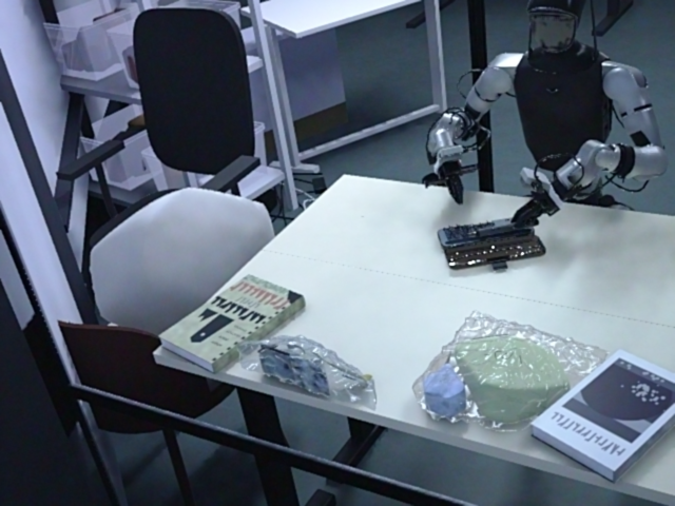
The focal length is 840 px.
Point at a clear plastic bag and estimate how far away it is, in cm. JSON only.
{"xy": [311, 356], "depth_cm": 146.9}
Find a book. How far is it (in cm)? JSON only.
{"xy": [628, 415], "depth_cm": 132.1}
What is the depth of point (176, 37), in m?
2.74
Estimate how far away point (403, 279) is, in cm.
178.7
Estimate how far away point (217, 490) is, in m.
2.41
